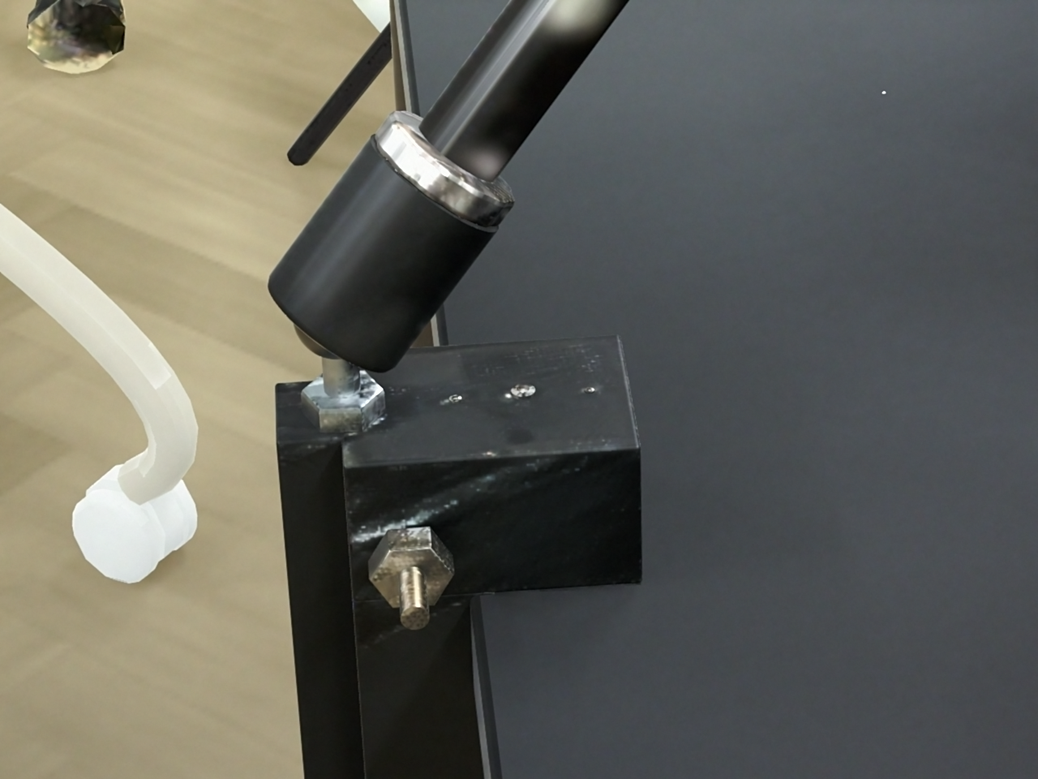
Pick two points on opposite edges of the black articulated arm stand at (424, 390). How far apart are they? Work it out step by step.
Actual size ≈ 7.7 cm
Endpoints: (274, 395), (629, 385)
Size in pixels = √((629 − 274)² + (395 − 385)²) = 355 px
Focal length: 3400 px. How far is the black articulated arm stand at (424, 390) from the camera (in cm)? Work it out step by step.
Distance from the camera = focal length × actual size / size in pixels = 3400 × 7.7 / 355 = 73.7 cm
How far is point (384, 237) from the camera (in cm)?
69.7
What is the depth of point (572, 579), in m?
0.735
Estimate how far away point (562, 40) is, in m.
0.691
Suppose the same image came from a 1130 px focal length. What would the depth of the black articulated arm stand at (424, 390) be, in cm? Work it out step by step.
Distance from the camera = focal length × actual size / size in pixels = 1130 × 7.7 / 355 = 24.5 cm
